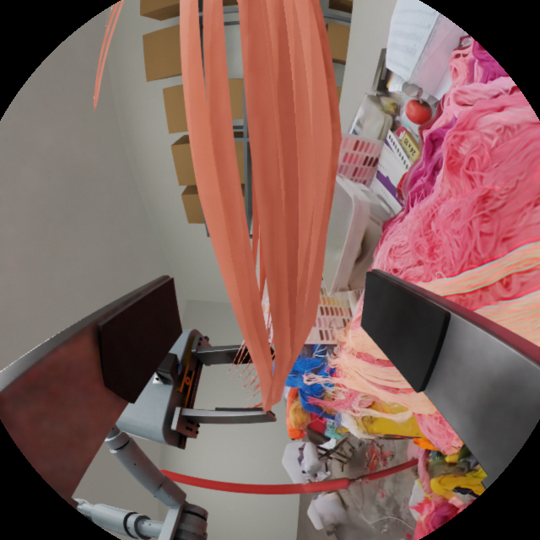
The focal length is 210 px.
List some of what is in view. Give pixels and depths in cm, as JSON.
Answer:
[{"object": "large orange thread skein", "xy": [297, 245], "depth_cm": 5.5}, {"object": "red rod", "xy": [387, 472], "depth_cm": 51.5}, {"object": "printed white sheet", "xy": [401, 68], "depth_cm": 19.0}]

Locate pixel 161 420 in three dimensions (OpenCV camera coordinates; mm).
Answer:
(-107, 149, 154)

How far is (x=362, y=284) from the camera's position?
1.559ft

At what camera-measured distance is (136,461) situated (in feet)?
0.642

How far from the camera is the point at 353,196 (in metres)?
0.350

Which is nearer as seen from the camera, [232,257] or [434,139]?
[232,257]

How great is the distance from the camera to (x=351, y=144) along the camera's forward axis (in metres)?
0.415

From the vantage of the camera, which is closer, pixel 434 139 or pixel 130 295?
pixel 130 295

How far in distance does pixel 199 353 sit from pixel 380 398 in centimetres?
39.0

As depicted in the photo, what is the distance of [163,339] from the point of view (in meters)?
0.075

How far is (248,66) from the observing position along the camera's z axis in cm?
2.6

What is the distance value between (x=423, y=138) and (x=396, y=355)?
1.175ft

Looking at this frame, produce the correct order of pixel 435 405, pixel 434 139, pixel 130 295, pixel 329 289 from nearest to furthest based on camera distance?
1. pixel 435 405
2. pixel 130 295
3. pixel 434 139
4. pixel 329 289

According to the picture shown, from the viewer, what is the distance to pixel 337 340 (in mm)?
493

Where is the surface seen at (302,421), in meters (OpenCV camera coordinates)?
(0.111, 0.517, 0.593)

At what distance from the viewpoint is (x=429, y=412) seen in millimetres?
204

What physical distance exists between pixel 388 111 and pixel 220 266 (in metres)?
0.532
